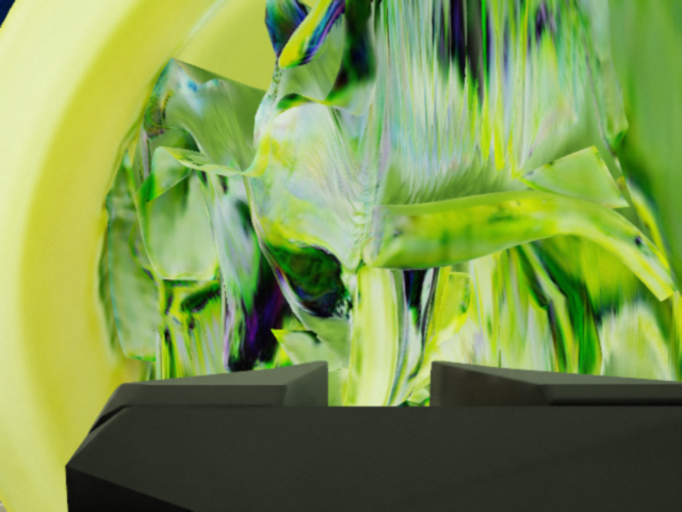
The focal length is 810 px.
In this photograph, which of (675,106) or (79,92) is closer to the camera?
(675,106)

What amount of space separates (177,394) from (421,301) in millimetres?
102

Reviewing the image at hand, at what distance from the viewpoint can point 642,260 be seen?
17.8cm

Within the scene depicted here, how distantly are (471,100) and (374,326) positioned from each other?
0.178ft

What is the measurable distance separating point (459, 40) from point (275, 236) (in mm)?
61

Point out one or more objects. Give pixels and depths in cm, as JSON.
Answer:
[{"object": "green stalk", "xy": [378, 328], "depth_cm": 17.4}, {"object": "green leaf", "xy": [298, 348], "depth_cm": 18.7}]

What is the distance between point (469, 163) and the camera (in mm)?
176

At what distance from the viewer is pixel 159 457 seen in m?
0.075

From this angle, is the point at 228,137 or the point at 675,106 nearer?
the point at 675,106

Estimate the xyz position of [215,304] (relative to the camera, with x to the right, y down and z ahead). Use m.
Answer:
(-0.044, 0.017, 0.282)

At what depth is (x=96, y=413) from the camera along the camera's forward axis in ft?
0.896

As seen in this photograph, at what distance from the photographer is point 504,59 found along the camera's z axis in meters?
0.184

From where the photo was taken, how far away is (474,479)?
7.3 cm

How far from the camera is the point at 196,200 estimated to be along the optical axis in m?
0.248

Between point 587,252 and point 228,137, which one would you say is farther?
point 228,137

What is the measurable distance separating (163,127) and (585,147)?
0.420 feet

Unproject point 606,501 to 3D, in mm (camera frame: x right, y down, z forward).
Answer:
(22, 21, 68)

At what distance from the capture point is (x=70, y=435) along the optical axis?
261 millimetres
